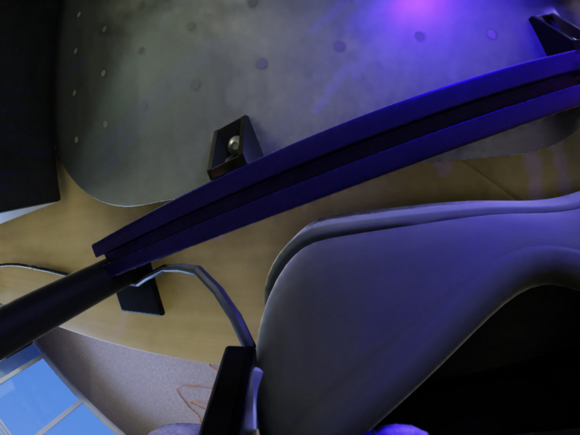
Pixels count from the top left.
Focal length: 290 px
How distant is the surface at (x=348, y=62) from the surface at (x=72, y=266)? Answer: Taking depth into account, the surface at (x=72, y=266) and the surface at (x=348, y=62) are 10.9 inches apart.
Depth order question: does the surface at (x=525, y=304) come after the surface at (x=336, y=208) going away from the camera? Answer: no
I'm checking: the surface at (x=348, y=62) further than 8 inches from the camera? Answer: no
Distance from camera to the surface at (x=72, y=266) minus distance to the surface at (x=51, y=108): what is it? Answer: Subtracting the depth of the surface at (x=51, y=108) from that of the surface at (x=72, y=266) gives 1.4 inches.
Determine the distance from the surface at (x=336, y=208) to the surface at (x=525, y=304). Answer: A straight line from the surface at (x=336, y=208) to the surface at (x=525, y=304) would be 3.9 inches long.
